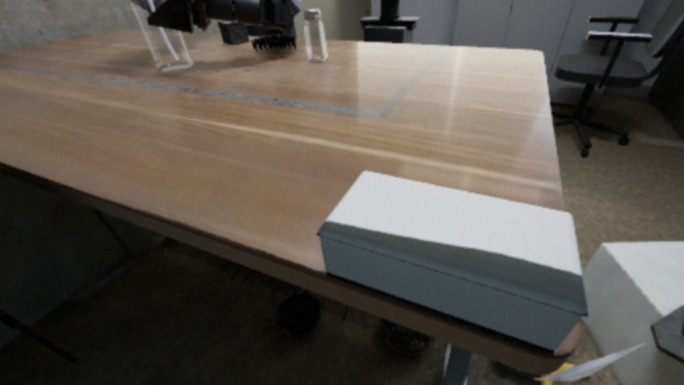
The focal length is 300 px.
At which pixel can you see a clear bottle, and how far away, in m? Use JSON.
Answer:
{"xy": [168, 43], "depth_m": 0.634}

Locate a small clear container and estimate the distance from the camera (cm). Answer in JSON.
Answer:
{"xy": [311, 42], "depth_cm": 64.4}

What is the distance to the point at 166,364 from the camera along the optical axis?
102.7 centimetres

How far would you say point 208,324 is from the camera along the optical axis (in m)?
1.128

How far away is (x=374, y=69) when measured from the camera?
0.602m

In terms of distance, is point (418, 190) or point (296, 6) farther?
point (296, 6)

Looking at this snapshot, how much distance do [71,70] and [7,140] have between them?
1.336ft

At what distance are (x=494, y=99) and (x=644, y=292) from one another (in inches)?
31.11

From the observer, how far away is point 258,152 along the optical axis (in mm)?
356

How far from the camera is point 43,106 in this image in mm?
542

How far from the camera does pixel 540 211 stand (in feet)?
0.567

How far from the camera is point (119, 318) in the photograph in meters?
1.189

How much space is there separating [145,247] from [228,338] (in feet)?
2.127

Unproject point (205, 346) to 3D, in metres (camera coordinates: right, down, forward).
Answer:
(-0.464, 0.538, 1.061)

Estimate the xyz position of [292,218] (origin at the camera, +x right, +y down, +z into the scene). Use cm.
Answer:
(-4.0, 2.2, 25.7)

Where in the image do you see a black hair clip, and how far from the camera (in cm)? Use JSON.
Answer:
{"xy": [270, 41], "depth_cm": 78.0}

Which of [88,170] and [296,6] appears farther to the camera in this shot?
[296,6]

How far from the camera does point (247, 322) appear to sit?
111.5cm

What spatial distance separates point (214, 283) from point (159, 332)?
23.7 centimetres

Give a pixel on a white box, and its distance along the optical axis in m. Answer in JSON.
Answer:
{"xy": [404, 243], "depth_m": 0.163}

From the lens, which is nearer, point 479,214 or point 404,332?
point 479,214
